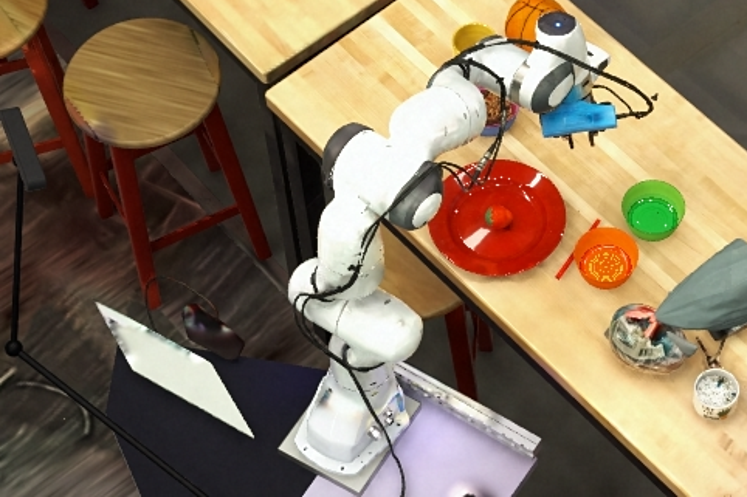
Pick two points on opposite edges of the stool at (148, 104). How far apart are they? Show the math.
Physical size ≈ 52.5 cm
Opposite edges: (123, 21), (189, 236)
Size in pixels = √((189 - 123)² + (236 - 21)²) = 225 px
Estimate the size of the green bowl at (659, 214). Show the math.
Physical size ≈ 11.8 cm
Opposite edges: (621, 210), (684, 210)
Size in pixels = 684 - 621 = 63 px
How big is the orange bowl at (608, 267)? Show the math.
Physical size ≈ 11.7 cm
Opposite edges: (575, 258), (638, 258)
Size in pixels = 638 - 575 = 63 px
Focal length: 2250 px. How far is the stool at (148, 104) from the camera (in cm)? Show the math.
Depth = focal length · physical size / size in pixels = 2250 · 52.5 / 225 = 525.0 cm
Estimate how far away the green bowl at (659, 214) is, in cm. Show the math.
Depth = focal length · physical size / size in pixels = 2250 · 11.8 / 63 = 421.4 cm
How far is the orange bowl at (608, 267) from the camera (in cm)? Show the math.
Depth = focal length · physical size / size in pixels = 2250 · 11.7 / 63 = 417.9 cm
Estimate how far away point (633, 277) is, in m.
4.177
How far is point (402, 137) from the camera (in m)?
3.678
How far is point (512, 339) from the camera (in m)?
4.189
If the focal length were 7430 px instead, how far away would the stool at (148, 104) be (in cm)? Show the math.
Depth = focal length · physical size / size in pixels = 7430 · 52.5 / 225 = 1733.7 cm
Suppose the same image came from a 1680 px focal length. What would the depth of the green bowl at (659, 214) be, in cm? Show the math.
Depth = focal length · physical size / size in pixels = 1680 · 11.8 / 63 = 314.7 cm
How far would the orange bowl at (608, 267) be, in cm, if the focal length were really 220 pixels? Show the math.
Depth = focal length · physical size / size in pixels = 220 · 11.7 / 63 = 40.9 cm
